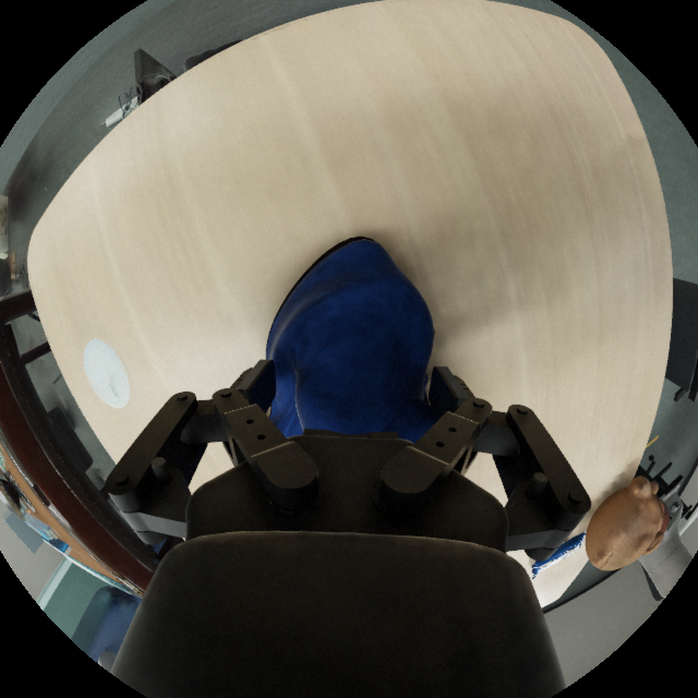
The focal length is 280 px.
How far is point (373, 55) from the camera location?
11.0 cm

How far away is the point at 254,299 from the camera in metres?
0.171

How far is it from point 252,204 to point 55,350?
297 mm

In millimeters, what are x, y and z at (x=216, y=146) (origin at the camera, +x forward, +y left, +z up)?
(135, 88, 134)

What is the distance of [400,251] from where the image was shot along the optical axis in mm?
159

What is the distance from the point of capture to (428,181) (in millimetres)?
143

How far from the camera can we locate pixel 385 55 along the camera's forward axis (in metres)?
0.110

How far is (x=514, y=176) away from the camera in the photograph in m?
0.137

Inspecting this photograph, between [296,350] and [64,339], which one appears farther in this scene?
[64,339]

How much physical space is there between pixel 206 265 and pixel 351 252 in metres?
0.100

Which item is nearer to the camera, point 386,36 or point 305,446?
point 305,446

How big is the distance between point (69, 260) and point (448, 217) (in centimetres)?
32.8

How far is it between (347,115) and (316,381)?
0.524 feet

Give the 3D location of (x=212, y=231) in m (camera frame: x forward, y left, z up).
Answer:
(0.156, 0.090, 0.077)

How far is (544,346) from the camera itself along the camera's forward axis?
0.176 metres

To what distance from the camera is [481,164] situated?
5.37 inches
